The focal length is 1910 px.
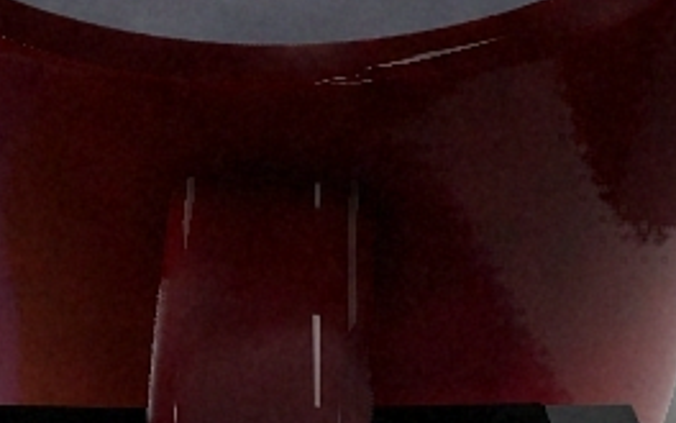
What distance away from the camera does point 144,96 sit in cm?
10.1

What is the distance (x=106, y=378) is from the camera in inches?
5.07

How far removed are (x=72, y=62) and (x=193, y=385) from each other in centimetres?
1.8

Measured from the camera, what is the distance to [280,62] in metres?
0.10

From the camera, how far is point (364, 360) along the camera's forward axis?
0.10 m

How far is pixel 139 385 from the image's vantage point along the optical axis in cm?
12.8

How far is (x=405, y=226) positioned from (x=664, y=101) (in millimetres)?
17

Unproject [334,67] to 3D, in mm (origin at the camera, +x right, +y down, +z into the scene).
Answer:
(0, -7, 99)

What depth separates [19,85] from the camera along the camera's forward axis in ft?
0.34

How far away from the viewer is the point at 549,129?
0.11m

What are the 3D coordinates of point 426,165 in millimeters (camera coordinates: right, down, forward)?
(5, -3, 106)

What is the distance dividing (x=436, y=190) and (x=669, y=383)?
0.06 metres

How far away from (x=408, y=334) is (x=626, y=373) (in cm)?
2.7

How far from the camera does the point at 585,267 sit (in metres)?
0.12

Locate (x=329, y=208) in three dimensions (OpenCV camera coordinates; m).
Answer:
(0.000, 0.000, 0.104)

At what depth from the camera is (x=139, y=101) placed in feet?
0.33
